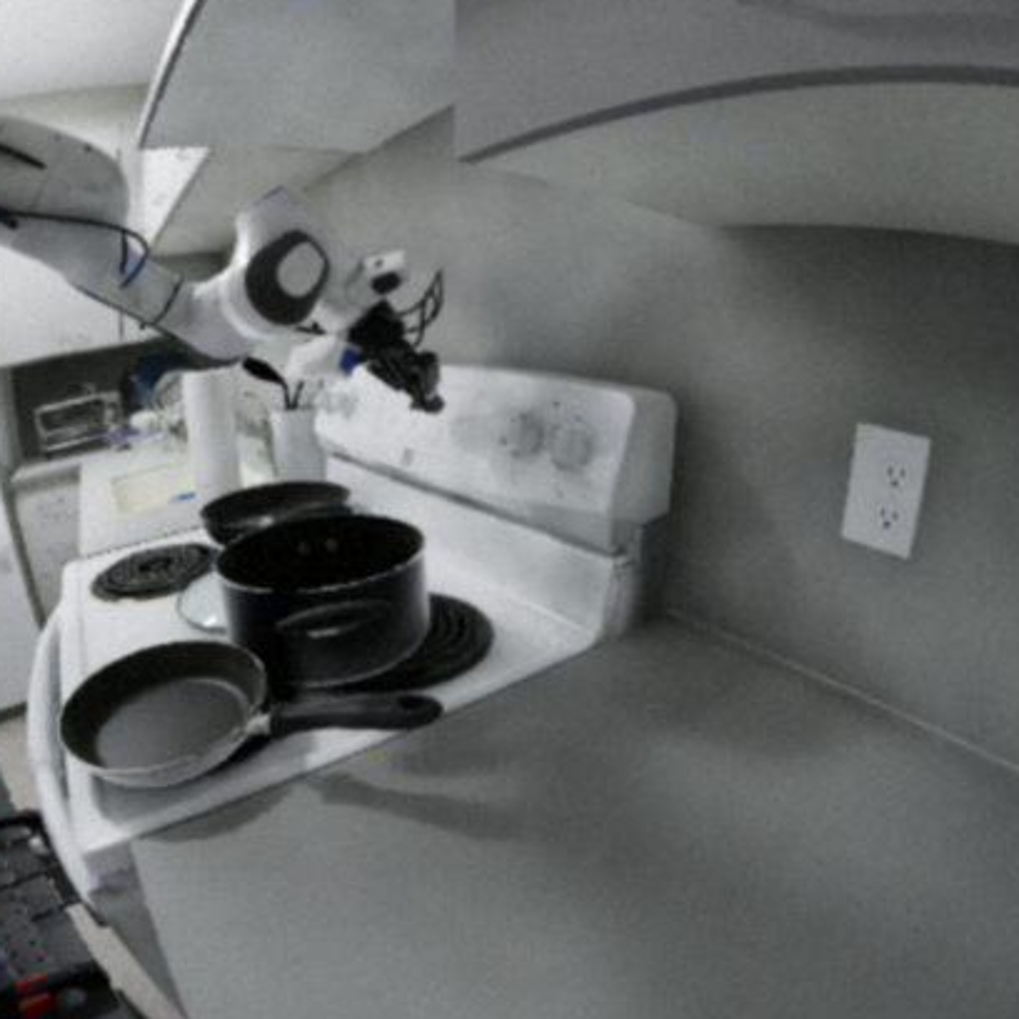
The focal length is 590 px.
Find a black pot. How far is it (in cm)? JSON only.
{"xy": [368, 613], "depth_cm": 46.7}
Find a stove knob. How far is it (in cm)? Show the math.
Location: (563, 450)
Endpoints: (562, 471), (576, 422)
Size in the image = √((576 − 562)² + (471 − 422)²) = 51 px
Physical size ≈ 5.5 cm
Depth = focal length × physical size ÷ size in the image = 590 × 5.5 ÷ 51 = 63.6 cm
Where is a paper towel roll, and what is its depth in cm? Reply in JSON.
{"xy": [206, 430], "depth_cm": 106.4}
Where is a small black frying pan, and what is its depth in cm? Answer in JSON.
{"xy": [133, 718], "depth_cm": 47.9}
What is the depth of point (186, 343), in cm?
54.2
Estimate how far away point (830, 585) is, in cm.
52.6
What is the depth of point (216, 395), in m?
1.05
